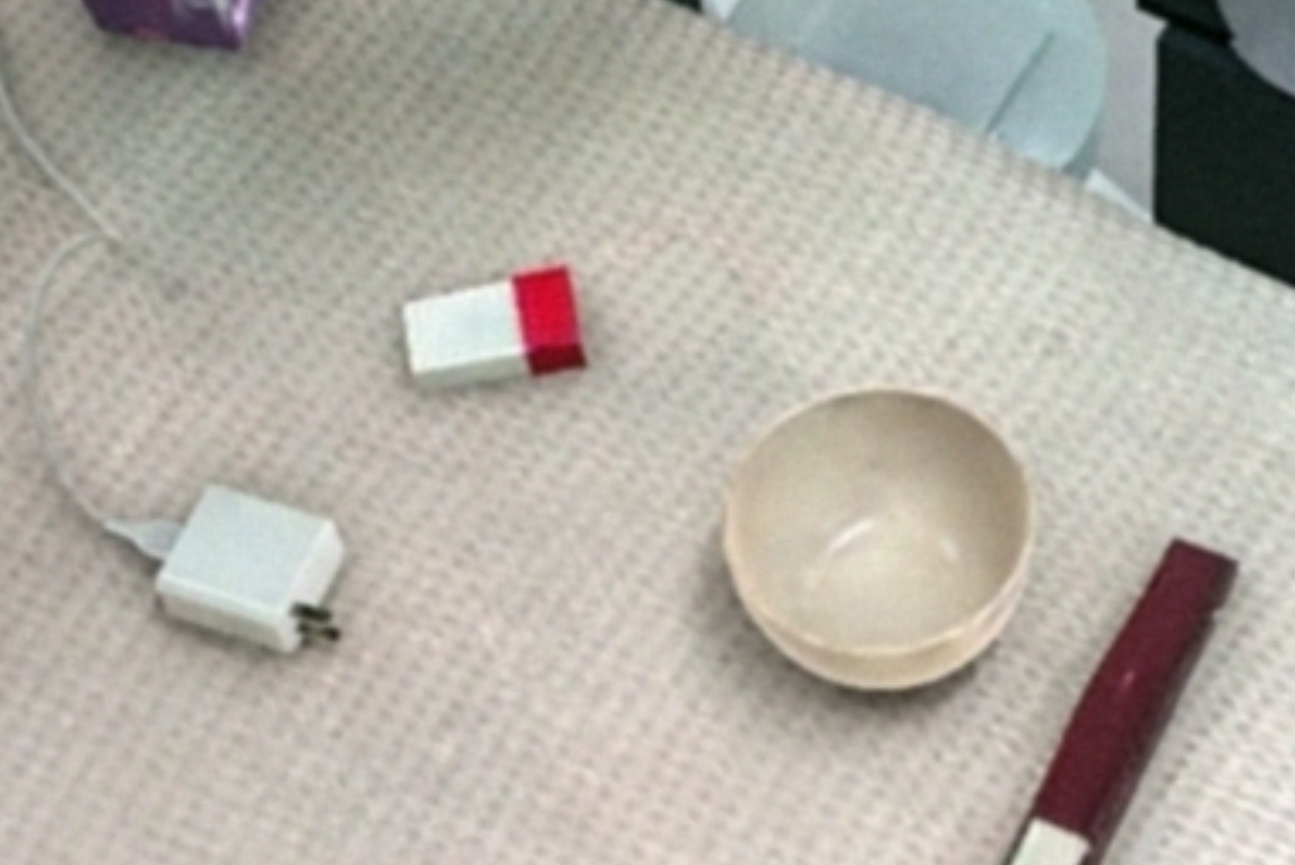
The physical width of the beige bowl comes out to 12 cm.
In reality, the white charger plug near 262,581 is 6 cm wide.
